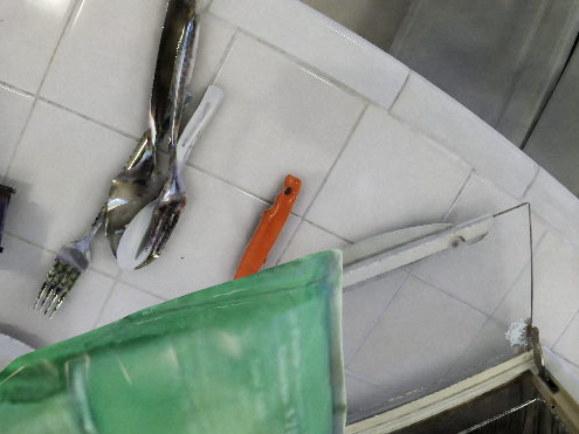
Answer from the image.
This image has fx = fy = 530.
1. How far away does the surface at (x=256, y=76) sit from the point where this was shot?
Roughly 14.6 in
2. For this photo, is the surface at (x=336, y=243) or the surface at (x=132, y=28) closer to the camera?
The surface at (x=132, y=28)
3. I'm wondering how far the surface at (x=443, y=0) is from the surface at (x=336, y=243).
Roughly 31.8 in
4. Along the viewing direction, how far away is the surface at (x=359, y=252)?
Roughly 16.4 in
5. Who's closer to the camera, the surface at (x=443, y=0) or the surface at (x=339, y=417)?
The surface at (x=339, y=417)
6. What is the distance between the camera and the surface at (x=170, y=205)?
Roughly 14.0 in
